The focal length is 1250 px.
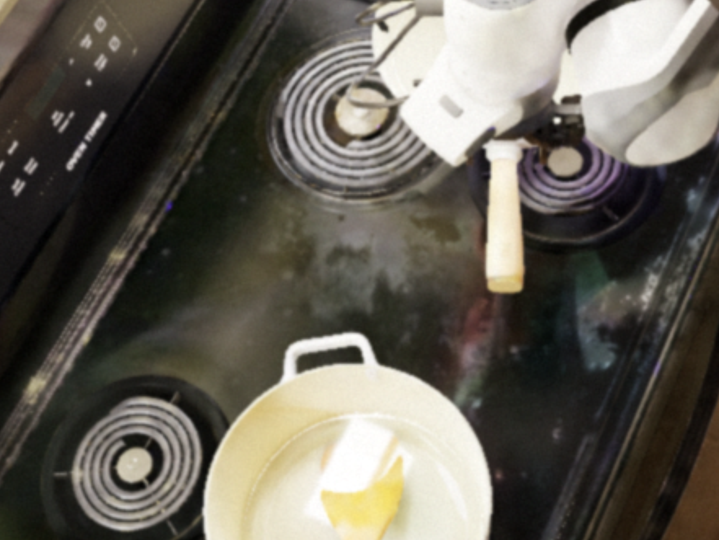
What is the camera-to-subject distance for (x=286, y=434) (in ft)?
3.840

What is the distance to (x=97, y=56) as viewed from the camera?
1.192 meters

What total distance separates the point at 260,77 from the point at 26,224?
0.366 m

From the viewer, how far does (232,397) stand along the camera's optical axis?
4.078ft

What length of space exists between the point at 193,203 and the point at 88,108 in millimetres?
195

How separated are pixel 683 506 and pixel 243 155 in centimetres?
105.6

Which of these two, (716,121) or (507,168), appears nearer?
(716,121)

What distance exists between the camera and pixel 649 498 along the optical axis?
1678 mm

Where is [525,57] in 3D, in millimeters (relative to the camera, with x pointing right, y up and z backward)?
(117, 149, -877)

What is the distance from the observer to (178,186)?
1362 mm

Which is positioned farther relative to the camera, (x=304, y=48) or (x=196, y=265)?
(x=304, y=48)

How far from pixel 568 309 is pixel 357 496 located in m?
0.281

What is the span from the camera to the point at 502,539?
3.730 ft

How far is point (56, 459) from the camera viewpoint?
124.1 centimetres

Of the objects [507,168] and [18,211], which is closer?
[18,211]

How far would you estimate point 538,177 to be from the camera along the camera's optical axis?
133.5cm

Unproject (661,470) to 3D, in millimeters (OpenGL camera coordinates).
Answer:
(406, -270, -1697)
